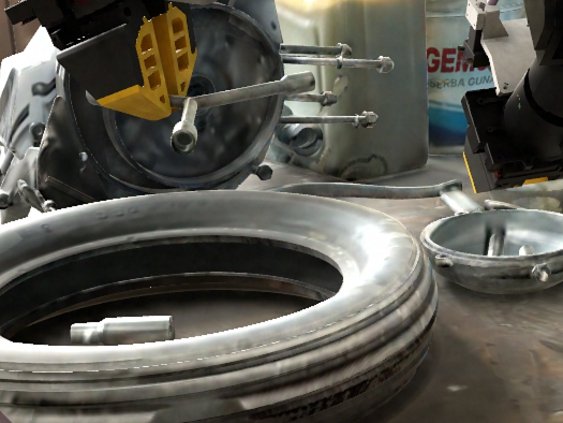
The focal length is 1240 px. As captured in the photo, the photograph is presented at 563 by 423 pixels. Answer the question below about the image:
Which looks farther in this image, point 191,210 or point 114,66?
point 191,210

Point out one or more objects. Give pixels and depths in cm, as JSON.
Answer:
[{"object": "tyre", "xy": [396, 307], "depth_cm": 78.2}, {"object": "round metal bowl", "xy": [458, 247], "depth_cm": 106.4}]

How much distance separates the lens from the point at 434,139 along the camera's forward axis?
1444 mm

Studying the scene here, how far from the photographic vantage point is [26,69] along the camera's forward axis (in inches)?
41.15

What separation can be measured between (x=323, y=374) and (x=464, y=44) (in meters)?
0.325

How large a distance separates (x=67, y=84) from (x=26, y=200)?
103 mm

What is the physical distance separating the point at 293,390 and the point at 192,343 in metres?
0.065

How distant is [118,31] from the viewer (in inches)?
27.75

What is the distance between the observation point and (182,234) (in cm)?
99.2

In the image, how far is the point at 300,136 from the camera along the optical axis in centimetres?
130.8

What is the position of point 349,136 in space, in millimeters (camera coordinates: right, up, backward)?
(72, 80, -1331)

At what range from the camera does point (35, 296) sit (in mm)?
1025

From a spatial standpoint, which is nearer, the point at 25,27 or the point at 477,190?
the point at 477,190

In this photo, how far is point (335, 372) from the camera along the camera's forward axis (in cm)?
73.2

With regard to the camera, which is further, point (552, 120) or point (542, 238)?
point (542, 238)

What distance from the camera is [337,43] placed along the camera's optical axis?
4.287 feet

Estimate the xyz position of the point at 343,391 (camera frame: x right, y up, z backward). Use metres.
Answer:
(0.037, -0.107, -0.738)

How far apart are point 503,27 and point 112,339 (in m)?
0.369
